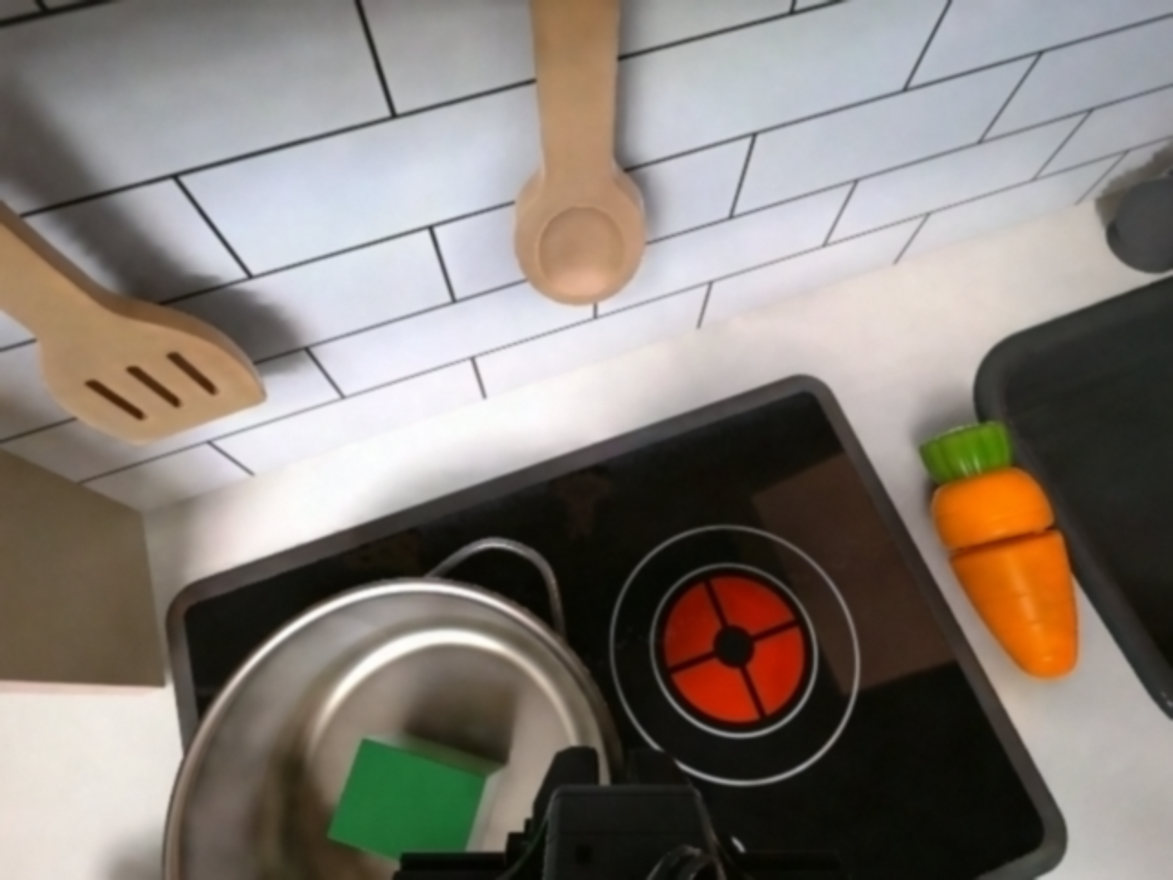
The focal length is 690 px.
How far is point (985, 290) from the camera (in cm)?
31.0
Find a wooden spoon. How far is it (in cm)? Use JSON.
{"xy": [569, 198], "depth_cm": 16.2}
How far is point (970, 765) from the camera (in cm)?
23.6
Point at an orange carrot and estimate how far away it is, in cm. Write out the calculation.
Position in the image: (1029, 611)
Edge pixels: (1003, 539), (1035, 677)
Size in pixels = sqrt((1035 - 1003)^2 + (677 - 539)^2) = 142 px
True size ≈ 4.9 cm
Distance from the camera = focal length * true size / size in pixels = 690 * 4.9 / 142 = 23.8 cm
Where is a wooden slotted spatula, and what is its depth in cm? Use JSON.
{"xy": [87, 367], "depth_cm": 15.6}
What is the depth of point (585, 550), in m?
0.263
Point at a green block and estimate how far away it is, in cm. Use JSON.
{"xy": [448, 787], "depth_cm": 18.8}
